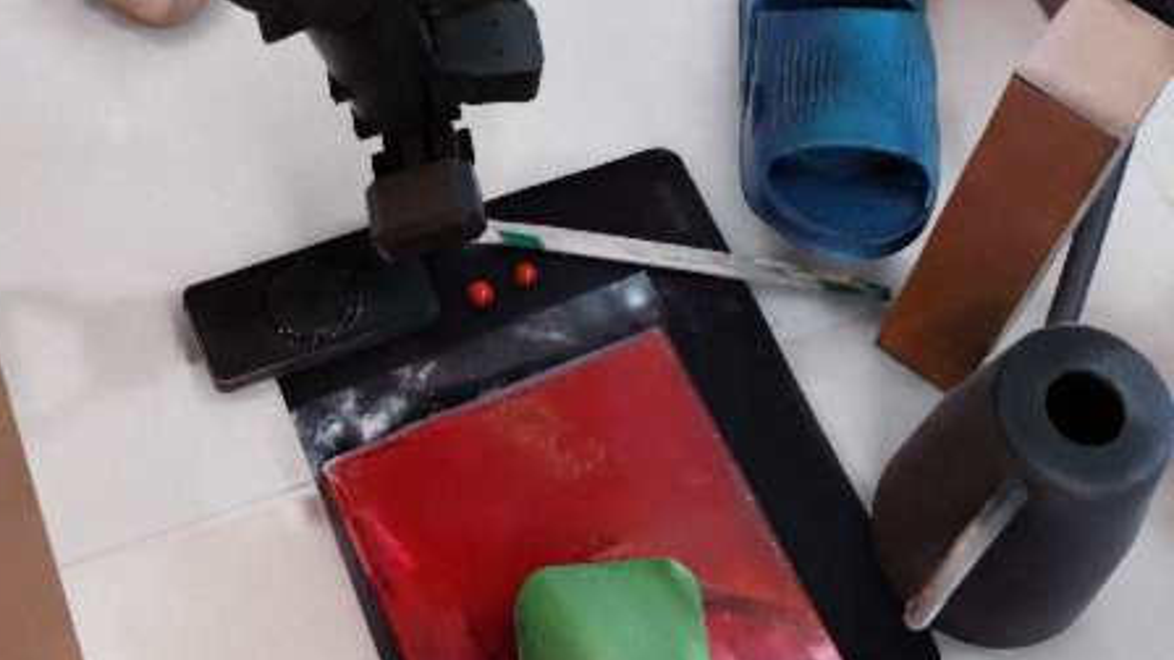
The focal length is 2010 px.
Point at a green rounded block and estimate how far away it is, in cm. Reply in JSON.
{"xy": [617, 624], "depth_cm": 104.4}
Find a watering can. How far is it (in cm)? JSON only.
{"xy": [1004, 493], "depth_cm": 96.8}
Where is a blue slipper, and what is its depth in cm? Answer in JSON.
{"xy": [816, 142], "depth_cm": 115.3}
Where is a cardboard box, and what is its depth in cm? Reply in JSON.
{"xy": [1031, 221], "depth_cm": 100.1}
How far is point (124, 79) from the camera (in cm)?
130.3
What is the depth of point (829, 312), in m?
1.203
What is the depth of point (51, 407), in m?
1.184
